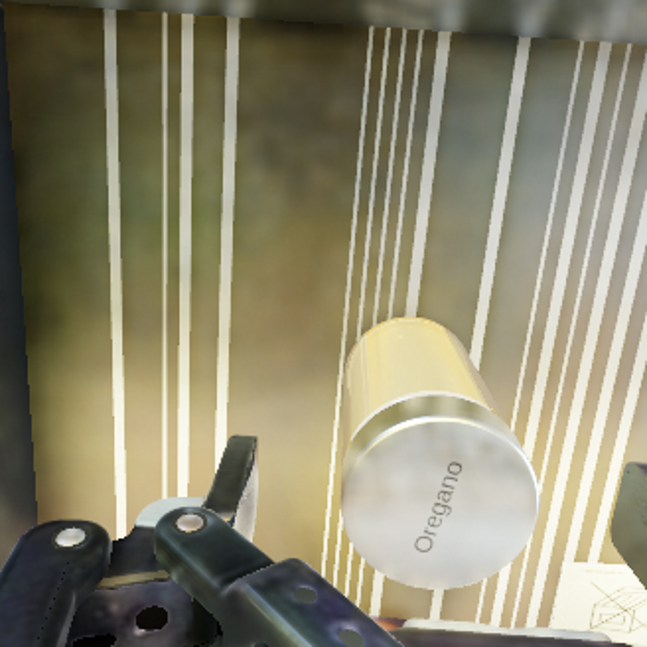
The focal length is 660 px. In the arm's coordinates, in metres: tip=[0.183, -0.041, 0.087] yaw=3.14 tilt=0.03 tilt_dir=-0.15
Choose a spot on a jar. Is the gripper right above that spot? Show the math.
Jar: pixel (385, 348)
Spot straight below the gripper: (409, 380)
Offset right in the image ≈ -0.012 m
Offset up in the image ≈ 0.019 m
Image right, in the arm's axes = (cos(yaw), sin(yaw)) = (cos(3.14), sin(3.14)) = (-1.000, 0.002)
Image up, in the arm's axes = (-sin(yaw), cos(yaw)) = (-0.002, -1.000)
Move = offset right × image right + offset up × image up = -0.012 × (-1.000, 0.002) + 0.019 × (-0.002, -1.000) = (0.012, -0.019) m
New position = tip + move = (0.183, -0.041) + (0.012, -0.019) = (0.195, -0.060) m
Distance to move = √(0.012² + (-0.019)²) = 0.022 m
Lined up (within 0.02 m)? 0.022 ≥ 0.02, so no
